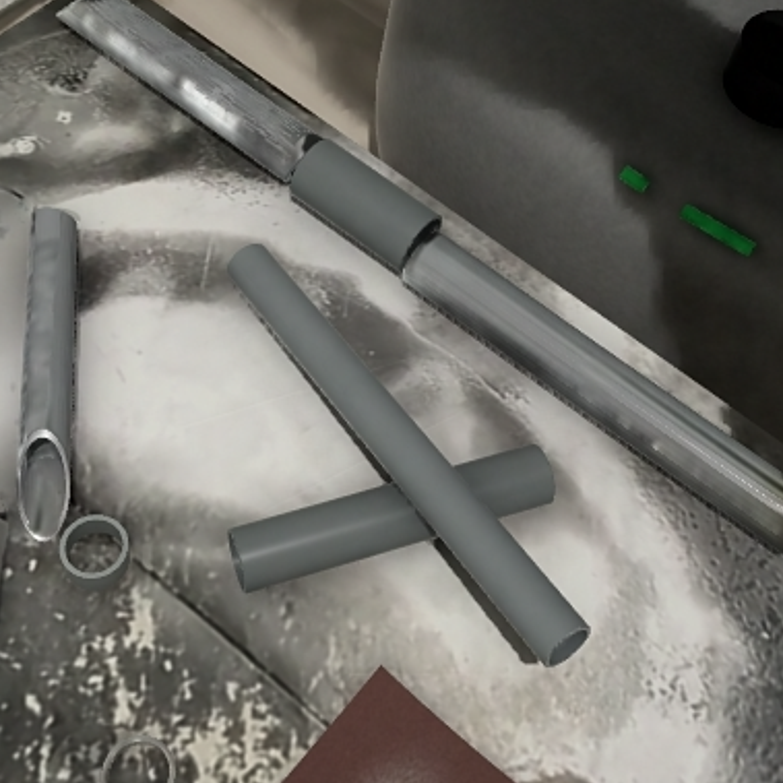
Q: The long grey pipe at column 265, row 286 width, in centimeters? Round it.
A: about 2 cm
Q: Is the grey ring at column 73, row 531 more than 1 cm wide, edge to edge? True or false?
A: true
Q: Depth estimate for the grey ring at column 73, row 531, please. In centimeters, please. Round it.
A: about 50 cm
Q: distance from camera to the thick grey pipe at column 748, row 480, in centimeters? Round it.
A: about 53 cm
